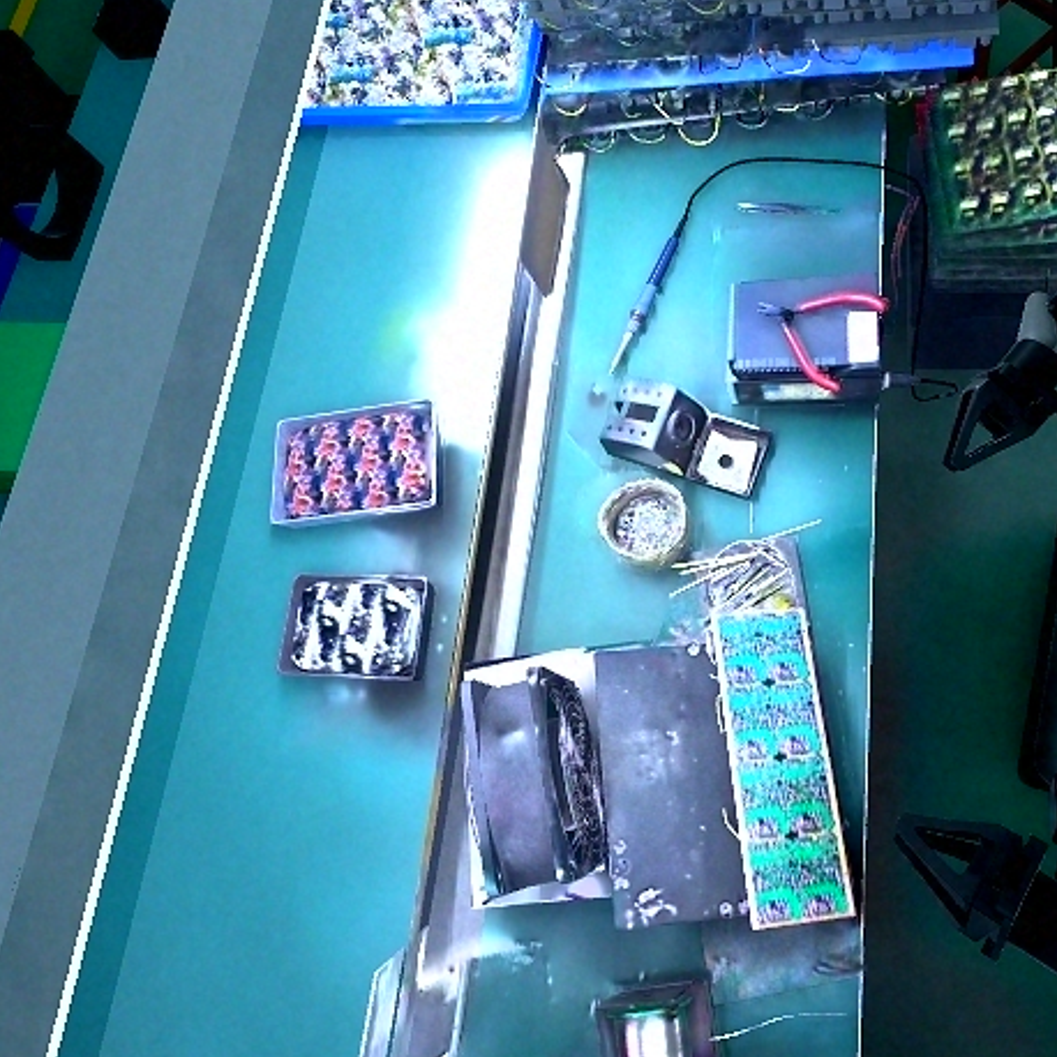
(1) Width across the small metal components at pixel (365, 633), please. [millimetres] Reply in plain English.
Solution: It measures about 94 millimetres.
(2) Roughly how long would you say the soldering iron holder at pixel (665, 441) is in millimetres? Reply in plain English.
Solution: About 189 millimetres.
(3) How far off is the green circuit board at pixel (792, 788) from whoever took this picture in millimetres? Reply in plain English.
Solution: Around 950 millimetres.
